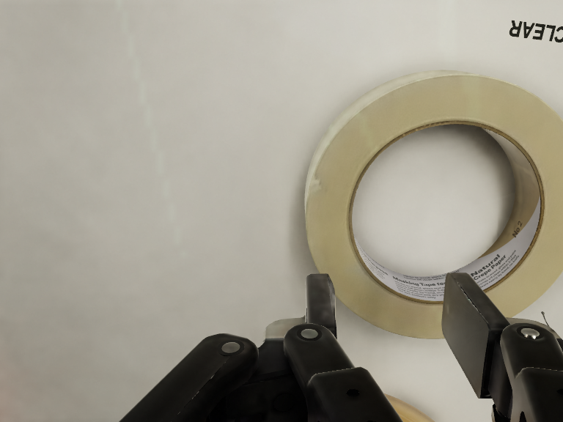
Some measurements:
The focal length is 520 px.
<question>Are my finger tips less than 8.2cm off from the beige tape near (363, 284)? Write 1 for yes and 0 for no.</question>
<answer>1</answer>
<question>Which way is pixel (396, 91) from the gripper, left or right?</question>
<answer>Right</answer>
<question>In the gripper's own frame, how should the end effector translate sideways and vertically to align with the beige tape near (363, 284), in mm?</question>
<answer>2mm to the right / 19mm down</answer>
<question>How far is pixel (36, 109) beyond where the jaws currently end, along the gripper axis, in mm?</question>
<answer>76mm</answer>
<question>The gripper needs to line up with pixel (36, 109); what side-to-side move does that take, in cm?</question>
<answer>14.3cm to the left</answer>
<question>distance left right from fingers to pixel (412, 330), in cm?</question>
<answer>2.5cm to the right</answer>
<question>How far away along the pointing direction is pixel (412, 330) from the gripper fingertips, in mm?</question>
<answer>54mm</answer>
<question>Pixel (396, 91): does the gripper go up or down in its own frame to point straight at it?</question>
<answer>Up</answer>
